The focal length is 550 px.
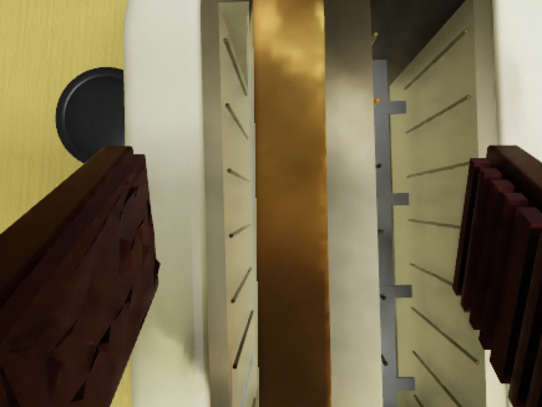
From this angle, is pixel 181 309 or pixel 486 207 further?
pixel 181 309

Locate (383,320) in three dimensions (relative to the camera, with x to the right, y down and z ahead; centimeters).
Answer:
(4.5, 4.7, 22.5)

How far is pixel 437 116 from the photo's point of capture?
0.188 meters

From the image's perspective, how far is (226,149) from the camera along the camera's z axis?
16.5 cm

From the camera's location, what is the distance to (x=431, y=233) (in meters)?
0.206

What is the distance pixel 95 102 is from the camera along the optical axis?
318 mm

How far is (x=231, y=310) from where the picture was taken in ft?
0.547

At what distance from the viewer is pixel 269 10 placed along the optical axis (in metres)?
0.128

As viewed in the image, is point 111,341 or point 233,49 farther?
point 233,49

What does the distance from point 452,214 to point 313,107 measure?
7.5 cm

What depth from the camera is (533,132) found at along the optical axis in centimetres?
15.1

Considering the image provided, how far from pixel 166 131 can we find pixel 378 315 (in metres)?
0.078

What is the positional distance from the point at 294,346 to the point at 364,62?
0.262 ft

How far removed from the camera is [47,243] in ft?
0.163

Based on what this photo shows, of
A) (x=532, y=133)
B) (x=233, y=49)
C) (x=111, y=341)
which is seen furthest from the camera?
(x=233, y=49)

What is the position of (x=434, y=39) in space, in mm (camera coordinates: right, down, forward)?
(57, -58, 194)

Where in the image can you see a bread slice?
(283, 395)

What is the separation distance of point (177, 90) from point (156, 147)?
0.056ft
